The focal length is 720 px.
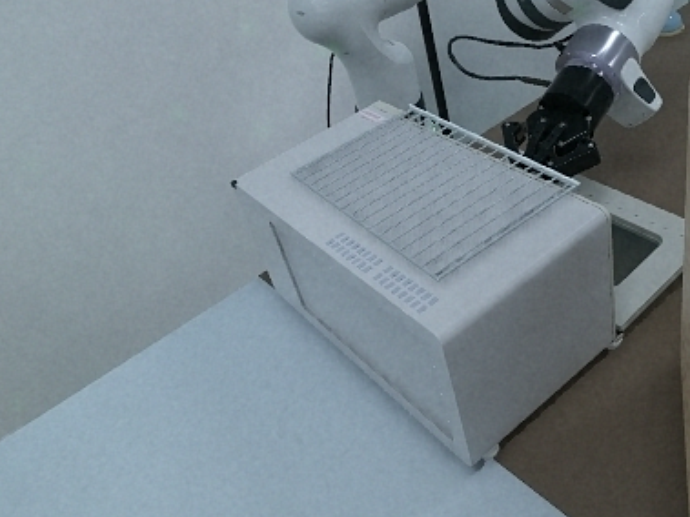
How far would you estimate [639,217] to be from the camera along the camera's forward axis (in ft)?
2.663

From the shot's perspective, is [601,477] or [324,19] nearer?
[601,477]

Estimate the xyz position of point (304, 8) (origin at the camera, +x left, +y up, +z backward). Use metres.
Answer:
(0.057, 0.359, -1.015)

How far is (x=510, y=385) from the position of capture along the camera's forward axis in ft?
2.098

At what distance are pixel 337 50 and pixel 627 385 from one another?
2.150 ft

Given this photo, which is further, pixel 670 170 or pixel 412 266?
pixel 670 170

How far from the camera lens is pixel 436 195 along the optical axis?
70.0 cm

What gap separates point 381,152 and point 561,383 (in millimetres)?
310

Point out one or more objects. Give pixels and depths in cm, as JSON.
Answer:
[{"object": "white toaster oven", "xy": [459, 383], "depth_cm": 59.3}]

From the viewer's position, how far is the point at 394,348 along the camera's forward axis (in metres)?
0.675

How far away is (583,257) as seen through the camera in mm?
624

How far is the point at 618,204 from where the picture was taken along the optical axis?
0.838 m

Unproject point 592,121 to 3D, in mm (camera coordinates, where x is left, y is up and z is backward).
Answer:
(-279, 154, -777)

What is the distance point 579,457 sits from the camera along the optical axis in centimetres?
65.2

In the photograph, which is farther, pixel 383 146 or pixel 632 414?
pixel 383 146

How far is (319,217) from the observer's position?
2.369 feet

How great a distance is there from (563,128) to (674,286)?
0.216m

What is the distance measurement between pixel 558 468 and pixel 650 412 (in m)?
0.107
